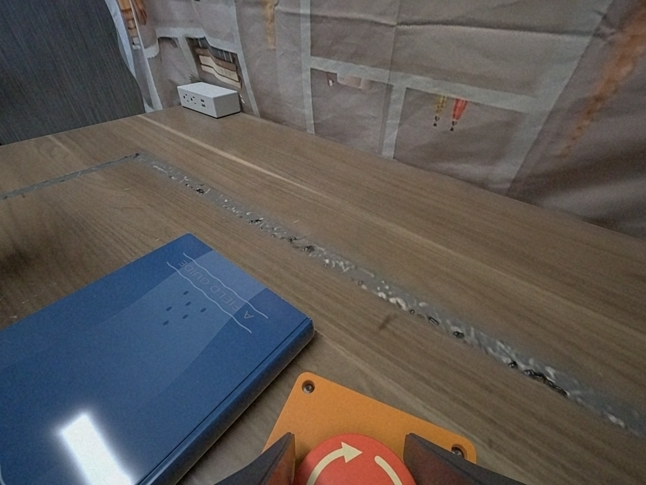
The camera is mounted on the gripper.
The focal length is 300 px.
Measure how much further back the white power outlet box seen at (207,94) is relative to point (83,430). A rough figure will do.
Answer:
Approx. 47 centimeters.
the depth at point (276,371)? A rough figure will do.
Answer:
Approx. 20 centimeters.
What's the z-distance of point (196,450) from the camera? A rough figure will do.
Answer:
Approx. 16 centimeters.
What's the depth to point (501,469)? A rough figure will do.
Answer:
Approx. 17 centimeters.
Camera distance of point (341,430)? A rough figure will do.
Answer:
Approx. 11 centimeters.
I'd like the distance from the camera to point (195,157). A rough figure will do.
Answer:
Approx. 49 centimeters.
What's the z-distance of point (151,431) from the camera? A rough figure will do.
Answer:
Approx. 16 centimeters.
